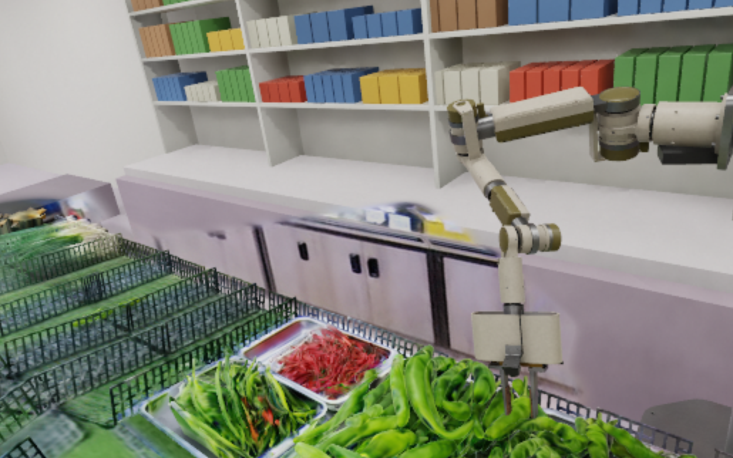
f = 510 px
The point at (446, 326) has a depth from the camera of 8.1 ft.
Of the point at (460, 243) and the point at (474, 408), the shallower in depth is the point at (474, 408).
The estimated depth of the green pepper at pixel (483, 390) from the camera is 3.5 ft.
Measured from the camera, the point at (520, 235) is 3.0 ft away.
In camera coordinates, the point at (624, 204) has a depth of 7.6 ft.
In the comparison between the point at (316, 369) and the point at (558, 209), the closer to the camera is the point at (316, 369).
